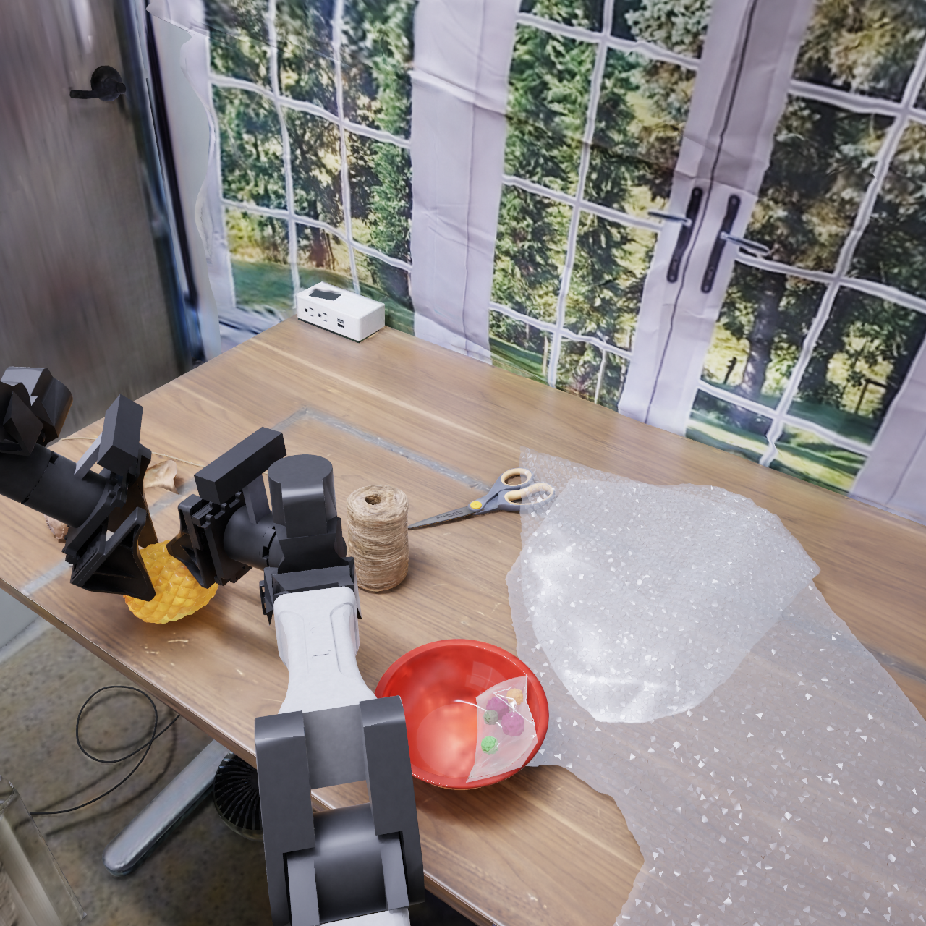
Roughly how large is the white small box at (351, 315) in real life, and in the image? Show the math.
True span ~ 15.8 cm
Opposite edges: (295, 295), (383, 327)
Apparent span = sqrt((383 - 295)**2 + (327 - 295)**2) = 94 px
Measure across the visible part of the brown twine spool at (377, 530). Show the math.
True span ~ 12.2 cm
Opposite edges: (377, 484), (377, 591)
Apparent span = 591 - 484 = 107 px
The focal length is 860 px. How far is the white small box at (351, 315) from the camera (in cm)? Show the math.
Depth = focal length * true span / apparent span = 860 * 15.8 / 94 = 144.6 cm
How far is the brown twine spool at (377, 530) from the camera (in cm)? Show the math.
Depth = focal length * true span / apparent span = 860 * 12.2 / 107 = 98.1 cm
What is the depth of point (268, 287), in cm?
162.6
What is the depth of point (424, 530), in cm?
107.4
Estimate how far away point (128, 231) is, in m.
2.482
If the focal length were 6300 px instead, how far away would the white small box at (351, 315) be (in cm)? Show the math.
Depth = focal length * true span / apparent span = 6300 * 15.8 / 94 = 1058.9 cm
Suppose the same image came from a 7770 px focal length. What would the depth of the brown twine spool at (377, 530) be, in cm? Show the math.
Depth = focal length * true span / apparent span = 7770 * 12.2 / 107 = 885.9 cm
